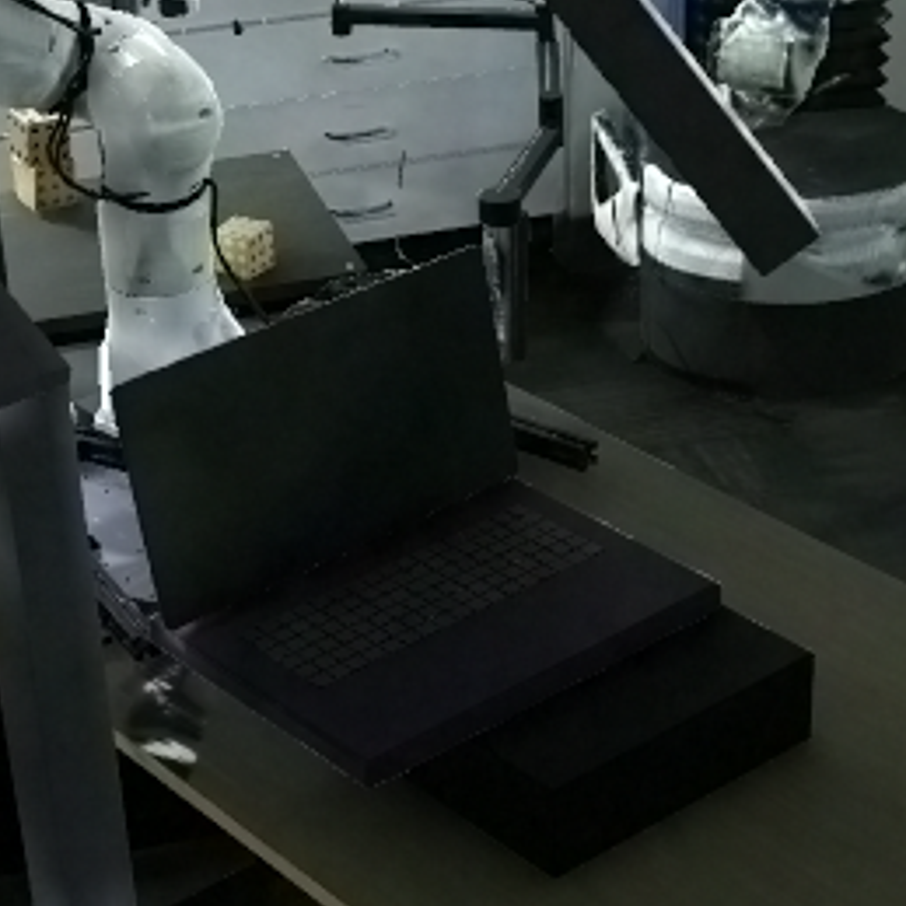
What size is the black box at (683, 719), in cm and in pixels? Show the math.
Physical size ≈ 32.2 cm
Opposite edges: (476, 827), (814, 651)
Size in the image = √((814 − 476)² + (827 − 651)²) = 381 px
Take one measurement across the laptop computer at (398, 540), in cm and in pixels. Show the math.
Physical size ≈ 39.6 cm
Opposite edges: (283, 318), (493, 723)
Size in the image = √((493 − 283)² + (723 − 318)²) = 456 px
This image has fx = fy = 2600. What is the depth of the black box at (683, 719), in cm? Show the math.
Depth = focal length × physical size / size in the image = 2600 × 32.2 / 381 = 219.7 cm
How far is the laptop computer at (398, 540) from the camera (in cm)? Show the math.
Depth = focal length × physical size / size in the image = 2600 × 39.6 / 456 = 225.8 cm
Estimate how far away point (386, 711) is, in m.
2.07
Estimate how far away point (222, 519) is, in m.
2.19
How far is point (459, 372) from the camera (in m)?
2.31
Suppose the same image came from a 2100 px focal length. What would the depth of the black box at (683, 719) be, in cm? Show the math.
Depth = focal length × physical size / size in the image = 2100 × 32.2 / 381 = 177.5 cm
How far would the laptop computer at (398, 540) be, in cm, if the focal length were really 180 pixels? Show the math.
Depth = focal length × physical size / size in the image = 180 × 39.6 / 456 = 15.6 cm
